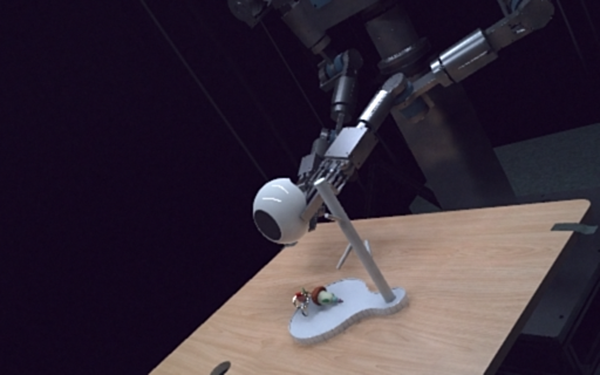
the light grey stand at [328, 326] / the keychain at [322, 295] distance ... 7 centimeters
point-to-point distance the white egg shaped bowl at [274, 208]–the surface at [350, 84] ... 61 centimeters
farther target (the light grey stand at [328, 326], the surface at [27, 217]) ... the surface at [27, 217]
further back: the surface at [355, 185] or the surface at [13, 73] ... the surface at [355, 185]
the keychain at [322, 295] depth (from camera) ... 102 centimeters
